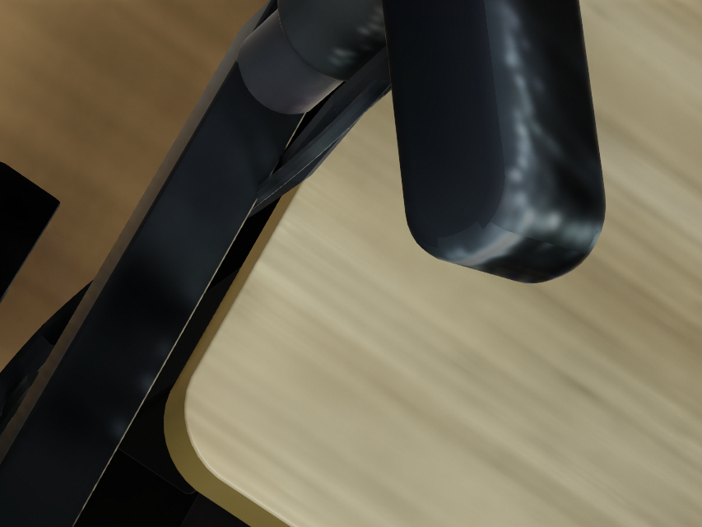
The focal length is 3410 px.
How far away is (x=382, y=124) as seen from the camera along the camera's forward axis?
40.04 inches

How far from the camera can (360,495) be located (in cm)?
98.2

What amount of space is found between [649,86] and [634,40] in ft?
0.049

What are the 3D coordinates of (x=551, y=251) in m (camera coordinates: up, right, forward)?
(0.002, 0.039, 0.664)

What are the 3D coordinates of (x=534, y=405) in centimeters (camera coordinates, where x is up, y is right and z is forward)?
(-4.2, 5.4, 101.2)

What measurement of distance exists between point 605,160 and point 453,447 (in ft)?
0.355

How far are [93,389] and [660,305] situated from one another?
0.347 meters

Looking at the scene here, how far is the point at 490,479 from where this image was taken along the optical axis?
1000mm

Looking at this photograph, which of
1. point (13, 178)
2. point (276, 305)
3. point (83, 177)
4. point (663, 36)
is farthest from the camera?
point (83, 177)

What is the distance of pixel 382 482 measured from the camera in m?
0.986

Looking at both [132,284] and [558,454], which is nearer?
[132,284]

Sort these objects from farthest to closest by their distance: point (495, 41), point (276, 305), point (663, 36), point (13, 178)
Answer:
point (663, 36), point (276, 305), point (13, 178), point (495, 41)

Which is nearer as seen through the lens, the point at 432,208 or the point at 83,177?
the point at 432,208

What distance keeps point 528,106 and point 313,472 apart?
1.090ft

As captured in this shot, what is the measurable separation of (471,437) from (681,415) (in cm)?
7.1

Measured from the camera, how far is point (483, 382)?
39.66 inches

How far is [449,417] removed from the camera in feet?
3.280

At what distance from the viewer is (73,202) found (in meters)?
1.158

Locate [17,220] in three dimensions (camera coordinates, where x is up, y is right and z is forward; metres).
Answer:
(0.011, -0.086, 0.882)

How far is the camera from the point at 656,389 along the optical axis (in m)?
1.030

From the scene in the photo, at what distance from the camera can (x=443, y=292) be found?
3.314 ft

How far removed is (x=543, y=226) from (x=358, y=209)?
1.147 ft
